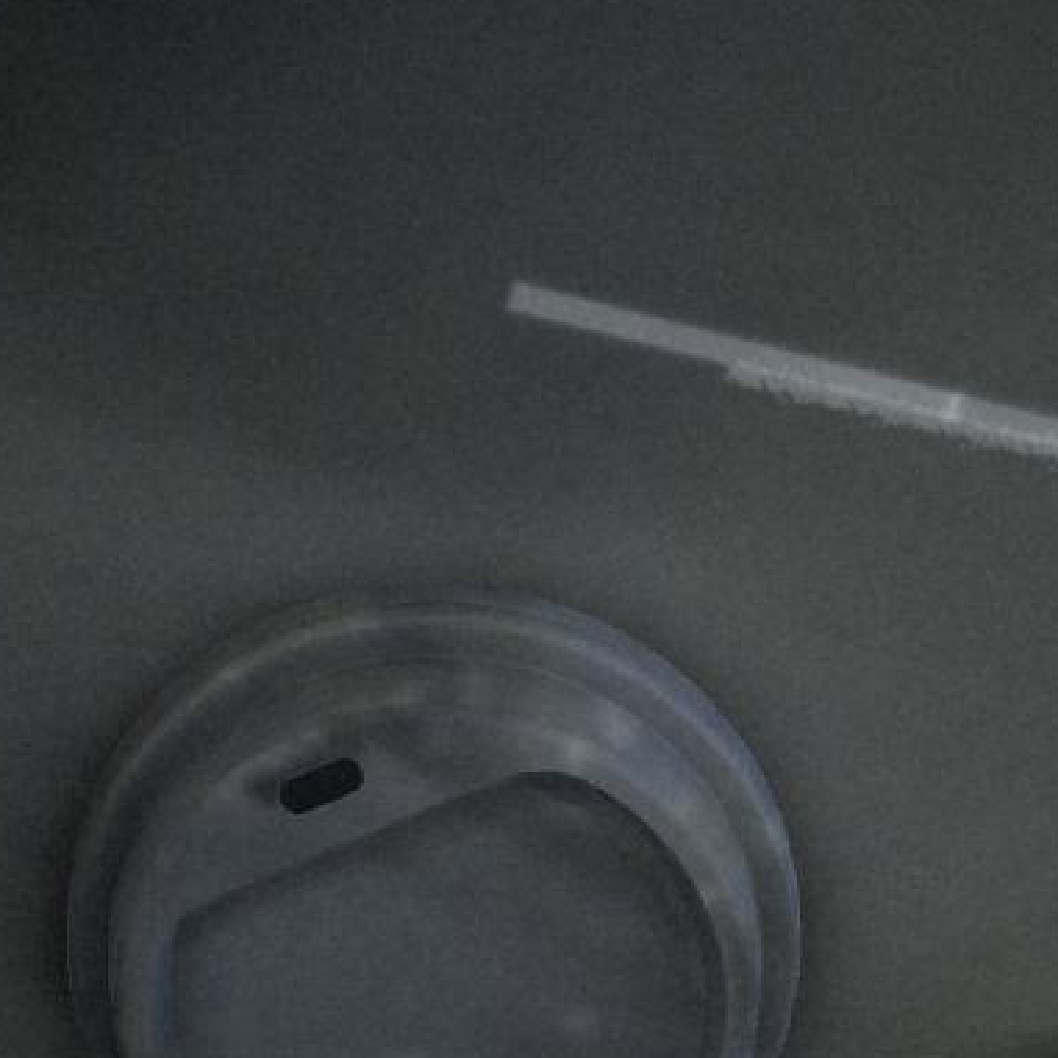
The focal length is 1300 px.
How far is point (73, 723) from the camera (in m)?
0.16
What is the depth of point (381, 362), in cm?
15.0
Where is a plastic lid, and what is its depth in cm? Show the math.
Location: (534, 906)
Opposite edges: (67, 903), (799, 903)
Apparent size = 799 - 67 = 732 px
Physical size ~ 8.8 cm
Distance from the camera = focal length * physical size / apparent size = 1300 * 8.8 / 732 = 15.6 cm
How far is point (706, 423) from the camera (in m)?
0.15
